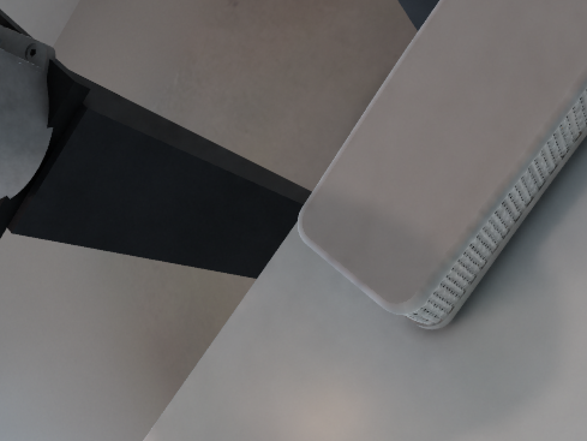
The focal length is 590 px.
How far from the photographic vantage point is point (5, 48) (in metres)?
0.580

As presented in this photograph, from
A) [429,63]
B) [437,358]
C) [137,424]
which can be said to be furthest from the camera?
[137,424]

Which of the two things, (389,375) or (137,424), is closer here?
(389,375)

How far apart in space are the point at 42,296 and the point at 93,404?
0.358 meters

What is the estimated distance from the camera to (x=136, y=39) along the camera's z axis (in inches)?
65.08

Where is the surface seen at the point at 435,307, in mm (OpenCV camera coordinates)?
(77, 47, 313)

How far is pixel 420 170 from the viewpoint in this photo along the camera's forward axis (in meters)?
0.303

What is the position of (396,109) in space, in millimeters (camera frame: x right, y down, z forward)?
(56, -59, 316)

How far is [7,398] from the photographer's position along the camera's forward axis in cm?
163.9

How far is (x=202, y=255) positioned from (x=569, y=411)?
0.556 m

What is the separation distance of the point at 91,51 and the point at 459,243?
5.486 feet

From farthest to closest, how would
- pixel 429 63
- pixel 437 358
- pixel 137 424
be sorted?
1. pixel 137 424
2. pixel 437 358
3. pixel 429 63

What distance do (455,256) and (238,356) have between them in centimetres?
18.7

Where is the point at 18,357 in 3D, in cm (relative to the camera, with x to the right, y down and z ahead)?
(-76.6, 38.4, 164.8)

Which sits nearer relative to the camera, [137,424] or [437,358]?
[437,358]

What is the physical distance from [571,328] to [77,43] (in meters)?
1.761

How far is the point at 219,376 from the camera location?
415mm

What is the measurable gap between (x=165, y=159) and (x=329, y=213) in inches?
14.16

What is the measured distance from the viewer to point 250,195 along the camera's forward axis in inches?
30.94

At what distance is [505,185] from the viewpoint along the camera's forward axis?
28.1cm

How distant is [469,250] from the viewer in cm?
29.8

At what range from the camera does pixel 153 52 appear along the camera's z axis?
1611 millimetres
